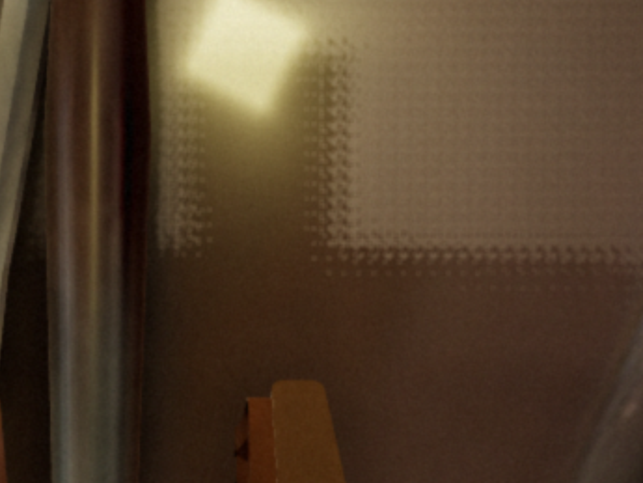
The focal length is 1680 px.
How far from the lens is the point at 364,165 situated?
0.173 meters

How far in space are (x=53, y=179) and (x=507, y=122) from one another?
0.046m

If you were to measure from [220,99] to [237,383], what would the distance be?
0.030 meters

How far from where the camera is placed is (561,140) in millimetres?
173

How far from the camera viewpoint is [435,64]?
0.171 m

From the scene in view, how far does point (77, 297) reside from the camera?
0.539 ft

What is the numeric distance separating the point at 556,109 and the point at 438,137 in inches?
0.47

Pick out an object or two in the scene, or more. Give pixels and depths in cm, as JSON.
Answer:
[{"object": "pen", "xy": [84, 250], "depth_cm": 16.3}]

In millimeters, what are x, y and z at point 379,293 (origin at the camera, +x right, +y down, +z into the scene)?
(6, 5, 175)

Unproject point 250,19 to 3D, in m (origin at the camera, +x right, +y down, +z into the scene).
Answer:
(-0.007, -0.022, 0.170)

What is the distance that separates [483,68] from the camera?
17.1cm

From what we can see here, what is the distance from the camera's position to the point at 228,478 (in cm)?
17.9

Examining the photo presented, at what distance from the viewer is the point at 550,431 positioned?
0.178 metres

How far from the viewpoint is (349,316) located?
176 mm
